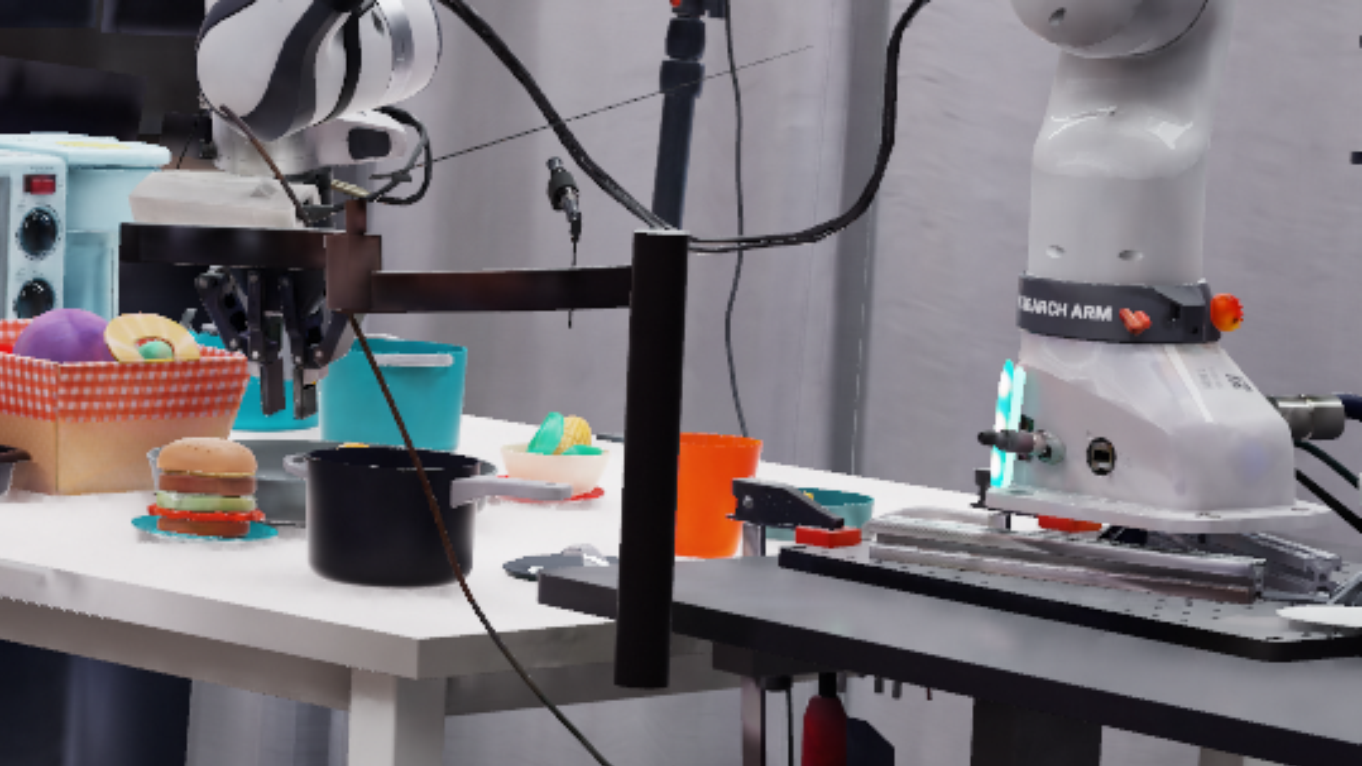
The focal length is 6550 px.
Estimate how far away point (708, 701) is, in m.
5.907
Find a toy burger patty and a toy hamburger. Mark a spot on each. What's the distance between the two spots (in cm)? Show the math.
Toy burger patty: pixel (248, 486), depth ≈ 445.1 cm
Toy hamburger: pixel (210, 448), depth ≈ 444.0 cm
Offset in the image plane ≈ 3.6 cm
Depth offset = 445.1 - 444.0 = 1.1 cm
Distance = √(offset in the image plane² + depth offset²) = √(3.6² + 1.1²) = 3.8 cm
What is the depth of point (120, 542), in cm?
443.4
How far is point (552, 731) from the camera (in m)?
6.077
